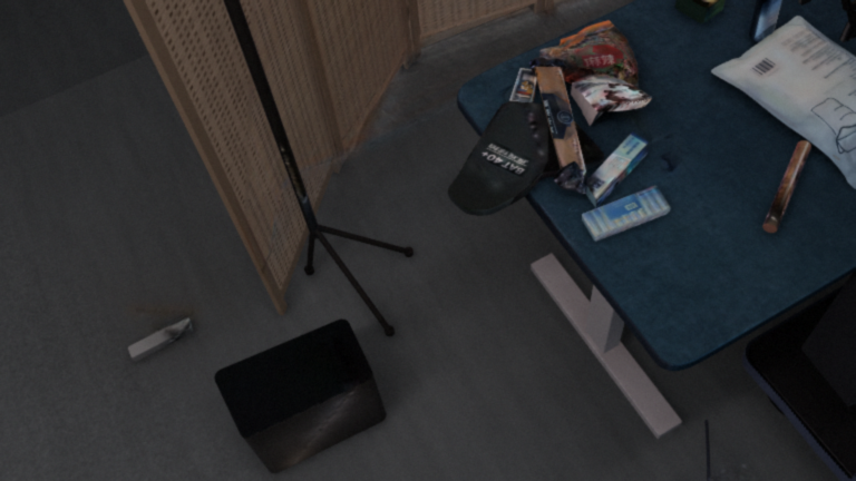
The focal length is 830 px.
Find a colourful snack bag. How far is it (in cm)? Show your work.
Location: (594, 58)
Edges: (540, 49), (634, 55)
Size in pixels = √((634 - 540)² + (55 - 49)²) = 94 px
Actual size ≈ 18.0 cm
Distance from the camera = focal length × actual size / size in pixels = 830 × 18.0 / 94 = 158.9 cm
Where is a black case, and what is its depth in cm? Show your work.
Location: (279, 408)
Edges: (236, 427), (368, 364)
Size in pixels = √((368 - 236)² + (427 - 364)²) = 146 px
Actual size ≈ 31.9 cm
Distance from the camera = focal length × actual size / size in pixels = 830 × 31.9 / 146 = 181.3 cm
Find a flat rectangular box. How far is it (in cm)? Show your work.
Location: (638, 203)
Edges: (587, 228), (664, 198)
Size in pixels = √((664 - 587)² + (228 - 198)²) = 83 px
Actual size ≈ 14.9 cm
Distance from the camera = focal length × actual size / size in pixels = 830 × 14.9 / 83 = 149.0 cm
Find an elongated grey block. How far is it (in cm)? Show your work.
Location: (158, 341)
Edges: (130, 354), (191, 324)
Size in pixels = √((191 - 130)² + (354 - 324)²) = 68 px
Actual size ≈ 17.3 cm
Distance from the camera = focal length × actual size / size in pixels = 830 × 17.3 / 68 = 211.2 cm
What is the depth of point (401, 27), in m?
2.566
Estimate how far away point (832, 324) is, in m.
1.537
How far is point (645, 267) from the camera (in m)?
1.396
